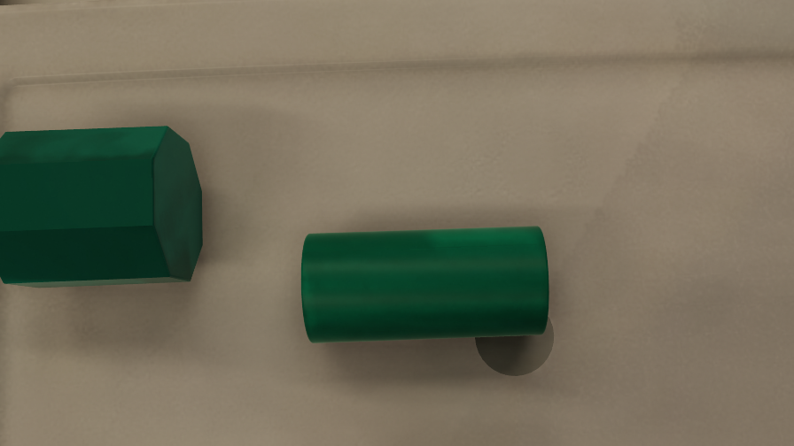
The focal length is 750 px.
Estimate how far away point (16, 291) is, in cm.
20.6
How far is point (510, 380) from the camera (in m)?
0.206
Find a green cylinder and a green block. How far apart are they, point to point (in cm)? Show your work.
Green cylinder: pixel (337, 296), depth ≈ 17.8 cm
Green block: pixel (43, 203), depth ≈ 16.9 cm
Gap in the image plane ≈ 6.9 cm
Depth gap = 17.8 - 16.9 = 0.9 cm
Total distance = sqrt(gap in the image plane^2 + depth gap^2) = sqrt(6.9^2 + 0.9^2) = 7.0 cm
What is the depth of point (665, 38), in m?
0.213
